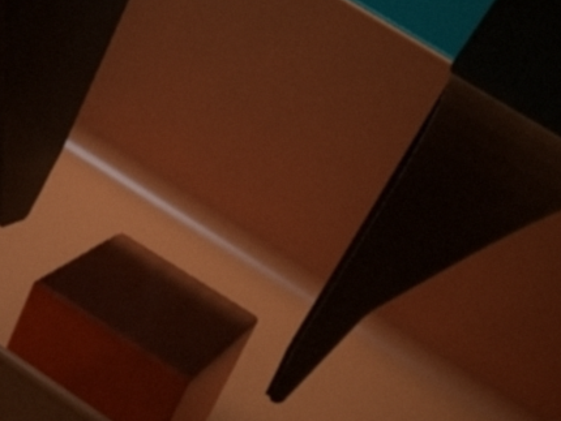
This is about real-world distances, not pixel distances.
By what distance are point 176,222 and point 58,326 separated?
110 millimetres

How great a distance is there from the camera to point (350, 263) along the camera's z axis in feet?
0.580

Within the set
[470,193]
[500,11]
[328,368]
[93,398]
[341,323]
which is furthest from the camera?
[328,368]

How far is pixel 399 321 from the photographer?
305mm

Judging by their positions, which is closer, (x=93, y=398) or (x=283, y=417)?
(x=93, y=398)

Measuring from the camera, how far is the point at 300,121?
0.304 metres

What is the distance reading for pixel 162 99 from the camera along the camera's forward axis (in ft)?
1.036

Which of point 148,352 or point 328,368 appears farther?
point 328,368

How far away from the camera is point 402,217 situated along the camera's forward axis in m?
0.164

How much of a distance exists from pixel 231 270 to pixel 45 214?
0.148 ft

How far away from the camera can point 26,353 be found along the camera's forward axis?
211 mm

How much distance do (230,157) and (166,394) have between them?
0.380 feet

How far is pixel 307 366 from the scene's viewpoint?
20.1 centimetres

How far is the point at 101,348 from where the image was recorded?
206 millimetres

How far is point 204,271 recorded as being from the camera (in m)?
0.301

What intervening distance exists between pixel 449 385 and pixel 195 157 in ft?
0.261

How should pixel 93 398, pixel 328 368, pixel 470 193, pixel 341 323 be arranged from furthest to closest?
pixel 328 368, pixel 93 398, pixel 341 323, pixel 470 193

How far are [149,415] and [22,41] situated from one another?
0.060 metres

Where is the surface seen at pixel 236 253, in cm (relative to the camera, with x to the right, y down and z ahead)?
(-1.0, 1.0, 31.4)

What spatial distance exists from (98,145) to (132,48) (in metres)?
0.025

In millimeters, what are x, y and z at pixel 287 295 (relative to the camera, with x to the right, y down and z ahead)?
(2, 20, 309)

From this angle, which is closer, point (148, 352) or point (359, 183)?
point (148, 352)

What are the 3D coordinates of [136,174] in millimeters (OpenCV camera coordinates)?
(-35, -9, 321)
